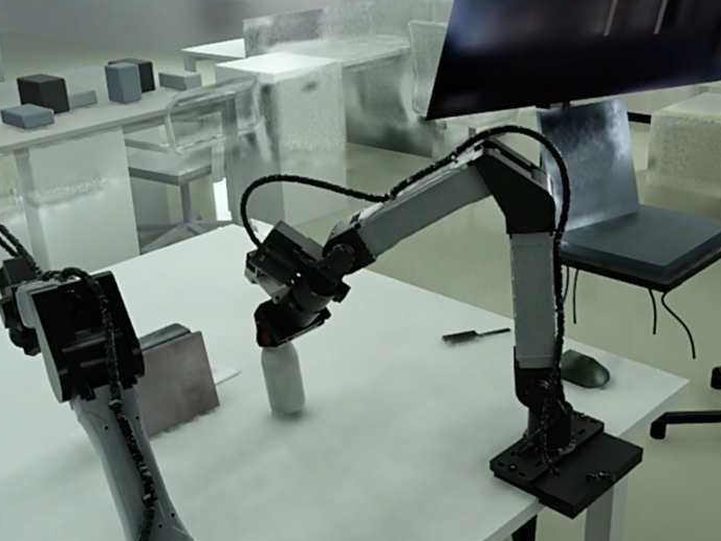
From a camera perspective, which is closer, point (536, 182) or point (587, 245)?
point (536, 182)

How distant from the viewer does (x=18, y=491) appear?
128.6 centimetres

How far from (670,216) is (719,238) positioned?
114 millimetres

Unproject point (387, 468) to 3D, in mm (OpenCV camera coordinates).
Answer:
(38, 285, 1313)

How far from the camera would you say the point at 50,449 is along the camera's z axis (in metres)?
1.385

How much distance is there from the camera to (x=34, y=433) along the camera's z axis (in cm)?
142.8

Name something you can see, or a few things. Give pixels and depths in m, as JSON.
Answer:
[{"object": "bottle", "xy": [290, 397], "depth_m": 1.425}]

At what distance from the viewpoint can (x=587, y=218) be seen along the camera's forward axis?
67.92 inches

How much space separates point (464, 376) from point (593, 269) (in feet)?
0.996

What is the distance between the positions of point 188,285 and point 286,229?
2.517 ft

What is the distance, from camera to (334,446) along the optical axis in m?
1.369

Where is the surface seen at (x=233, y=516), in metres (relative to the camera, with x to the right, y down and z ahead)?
(-0.172, 0.332, 1.220)

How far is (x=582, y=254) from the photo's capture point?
1.657 metres

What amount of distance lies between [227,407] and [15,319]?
43.7 cm

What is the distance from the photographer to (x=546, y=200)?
3.725ft

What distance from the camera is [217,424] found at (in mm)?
1437

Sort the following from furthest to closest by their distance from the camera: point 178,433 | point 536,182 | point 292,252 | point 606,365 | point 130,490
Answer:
point 606,365 > point 178,433 > point 292,252 > point 536,182 > point 130,490

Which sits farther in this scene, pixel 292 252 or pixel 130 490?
pixel 292 252
